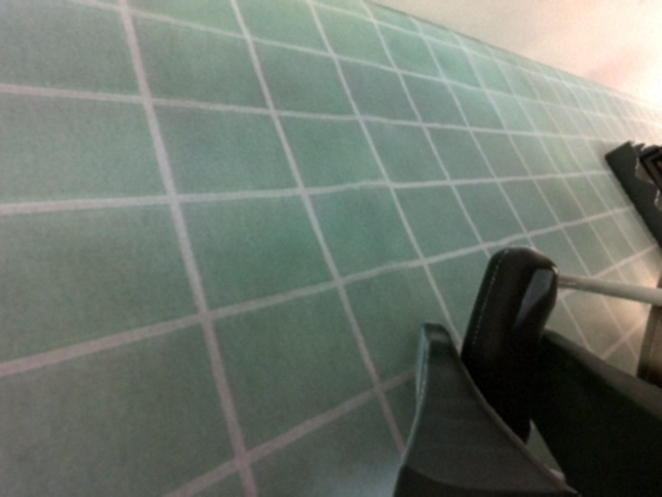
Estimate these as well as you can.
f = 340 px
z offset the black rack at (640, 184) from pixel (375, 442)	20.2 cm.
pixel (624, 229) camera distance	27.9 cm.
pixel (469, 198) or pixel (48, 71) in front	Pixel (48, 71).
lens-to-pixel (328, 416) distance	10.4 cm.
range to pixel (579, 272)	21.5 cm.
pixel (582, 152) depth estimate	30.9 cm.
